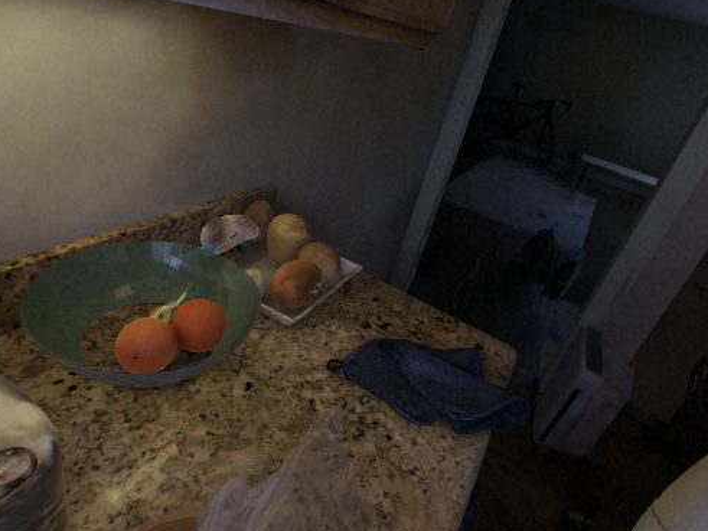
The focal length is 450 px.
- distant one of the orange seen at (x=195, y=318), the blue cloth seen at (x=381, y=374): the blue cloth
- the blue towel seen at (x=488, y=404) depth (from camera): 0.70 m
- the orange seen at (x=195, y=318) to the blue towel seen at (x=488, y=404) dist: 0.46 m
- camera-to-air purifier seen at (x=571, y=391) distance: 1.76 m
